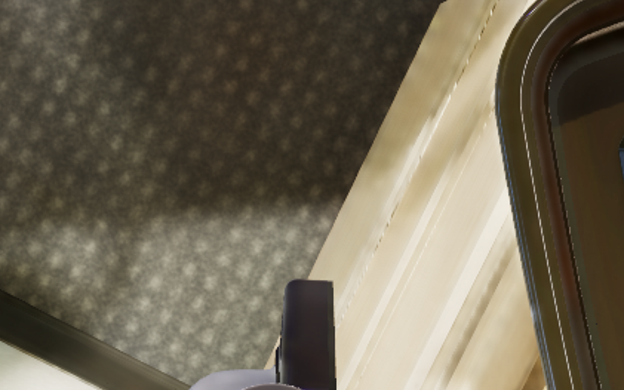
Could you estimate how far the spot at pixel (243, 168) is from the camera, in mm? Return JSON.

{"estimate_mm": 1045}

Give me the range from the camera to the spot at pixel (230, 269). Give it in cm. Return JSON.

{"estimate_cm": 105.7}

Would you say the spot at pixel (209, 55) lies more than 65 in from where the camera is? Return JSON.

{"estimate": false}

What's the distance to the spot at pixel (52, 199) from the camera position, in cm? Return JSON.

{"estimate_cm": 104.2}

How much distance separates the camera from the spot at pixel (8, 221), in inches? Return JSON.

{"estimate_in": 41.1}

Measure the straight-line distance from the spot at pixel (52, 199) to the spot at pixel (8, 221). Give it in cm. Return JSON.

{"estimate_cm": 5.2}

